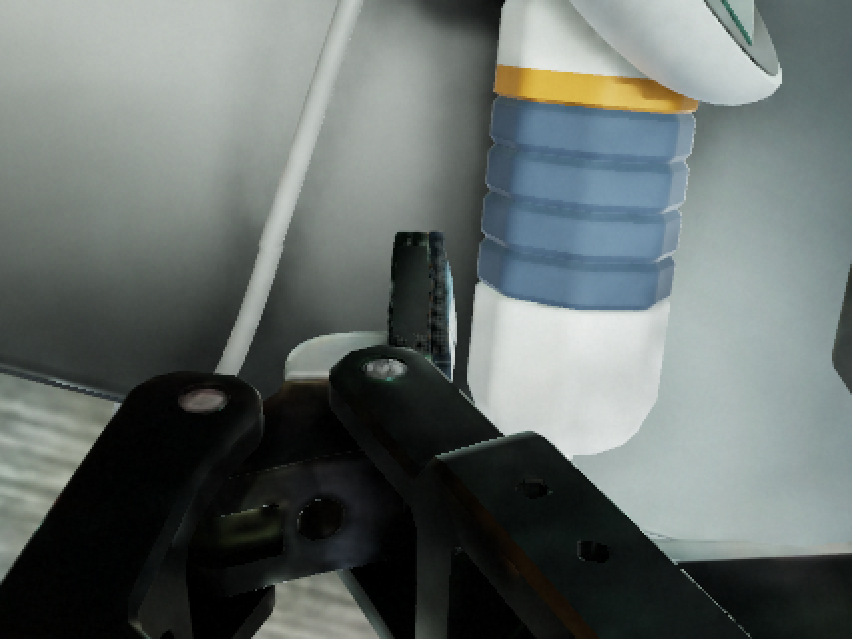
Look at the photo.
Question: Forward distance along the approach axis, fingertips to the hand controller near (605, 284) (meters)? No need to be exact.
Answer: Approx. 0.01 m

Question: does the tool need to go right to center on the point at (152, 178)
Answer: No

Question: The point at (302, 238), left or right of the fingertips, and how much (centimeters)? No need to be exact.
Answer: Left 5 cm

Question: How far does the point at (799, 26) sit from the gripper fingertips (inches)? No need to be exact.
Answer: Approx. 3 in

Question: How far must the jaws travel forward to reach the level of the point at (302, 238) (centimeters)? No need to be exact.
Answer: Approx. 3 cm

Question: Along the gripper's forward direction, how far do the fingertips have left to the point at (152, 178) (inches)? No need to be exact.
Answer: Approx. 1 in

